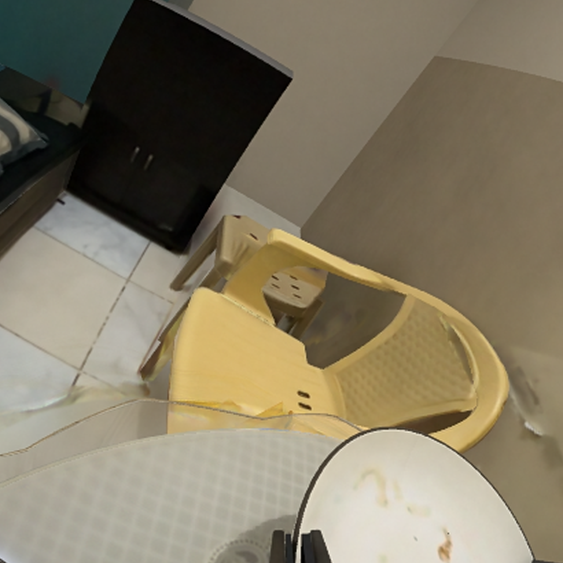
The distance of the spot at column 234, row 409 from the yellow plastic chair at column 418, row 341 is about 45.6 cm.
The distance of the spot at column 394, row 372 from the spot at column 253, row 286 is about 40.2 cm.
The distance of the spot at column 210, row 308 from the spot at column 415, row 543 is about 77.7 cm.
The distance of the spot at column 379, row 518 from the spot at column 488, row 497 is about 9.6 cm.
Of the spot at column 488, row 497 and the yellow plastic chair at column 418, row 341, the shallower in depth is the spot at column 488, row 497.
